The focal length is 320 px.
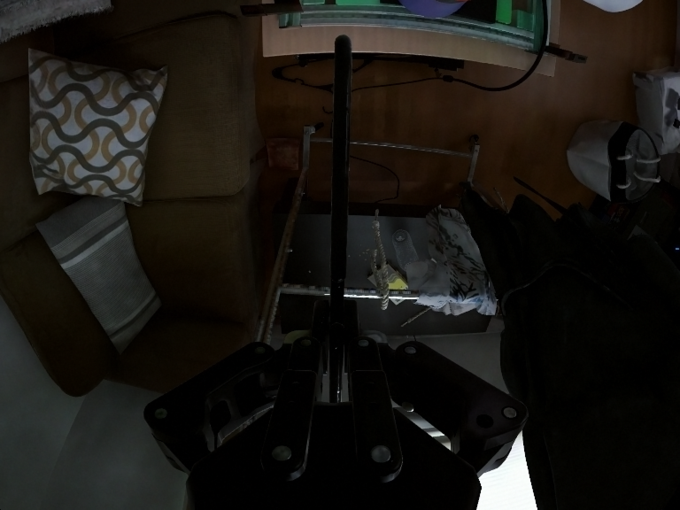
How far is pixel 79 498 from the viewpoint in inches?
32.16

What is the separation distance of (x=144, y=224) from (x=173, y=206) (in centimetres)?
15.7

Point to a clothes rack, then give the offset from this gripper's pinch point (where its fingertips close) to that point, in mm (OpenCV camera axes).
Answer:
[273,304], offset (-124, 59, 417)

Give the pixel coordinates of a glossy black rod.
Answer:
(337, 216)

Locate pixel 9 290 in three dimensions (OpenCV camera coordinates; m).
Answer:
(-1.140, 0.124, 0.684)

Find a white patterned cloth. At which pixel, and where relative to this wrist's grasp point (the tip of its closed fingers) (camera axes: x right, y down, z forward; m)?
[445,227], offset (0.290, -0.107, 0.671)

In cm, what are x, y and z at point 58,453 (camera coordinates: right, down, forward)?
(-142.8, 101.0, 96.0)

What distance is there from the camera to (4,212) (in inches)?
24.36

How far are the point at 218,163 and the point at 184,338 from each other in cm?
73.1

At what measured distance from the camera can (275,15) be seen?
469 millimetres

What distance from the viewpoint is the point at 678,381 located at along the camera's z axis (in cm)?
26.7

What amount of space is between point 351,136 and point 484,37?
88.0cm

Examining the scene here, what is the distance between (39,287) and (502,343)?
4.667ft

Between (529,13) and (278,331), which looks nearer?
(529,13)

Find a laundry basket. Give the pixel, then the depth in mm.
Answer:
(622, 176), 919 mm

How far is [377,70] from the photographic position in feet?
3.770

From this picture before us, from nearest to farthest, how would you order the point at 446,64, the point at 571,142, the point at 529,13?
the point at 529,13, the point at 446,64, the point at 571,142

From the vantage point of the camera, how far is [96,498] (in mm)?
849

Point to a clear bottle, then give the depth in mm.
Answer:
(406, 248), 940 mm

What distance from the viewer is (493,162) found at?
1.361 meters

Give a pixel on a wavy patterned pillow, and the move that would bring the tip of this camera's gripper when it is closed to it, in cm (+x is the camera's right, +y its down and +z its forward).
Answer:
[109,132], offset (-61.6, -36.1, 49.2)

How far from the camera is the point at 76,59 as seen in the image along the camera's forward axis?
657 mm
